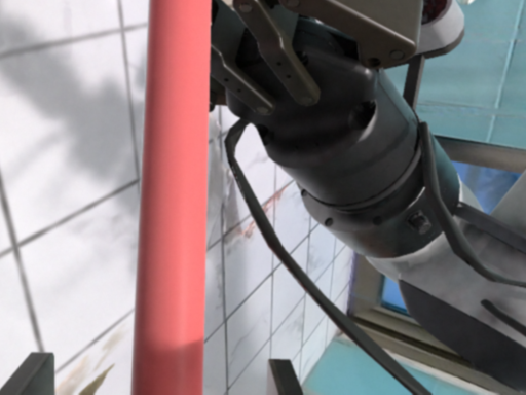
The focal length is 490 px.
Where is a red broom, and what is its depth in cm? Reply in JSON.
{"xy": [180, 278], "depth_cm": 16.2}
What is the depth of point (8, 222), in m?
0.388
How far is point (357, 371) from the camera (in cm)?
119.4
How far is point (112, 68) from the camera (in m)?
0.439
